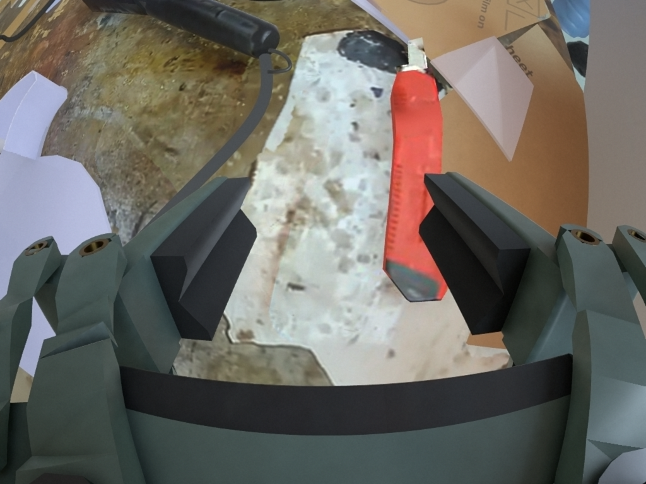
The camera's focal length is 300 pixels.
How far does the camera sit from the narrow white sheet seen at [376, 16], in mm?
Depth: 182 mm.

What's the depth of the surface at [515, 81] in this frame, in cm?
Roughly 17.1 cm.

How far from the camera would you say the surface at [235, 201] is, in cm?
Estimated at 7.9 cm.

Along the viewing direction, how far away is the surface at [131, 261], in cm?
Estimated at 4.5 cm.

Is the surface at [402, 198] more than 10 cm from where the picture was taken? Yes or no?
yes

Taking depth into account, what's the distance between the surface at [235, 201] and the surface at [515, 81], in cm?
~22.0 cm

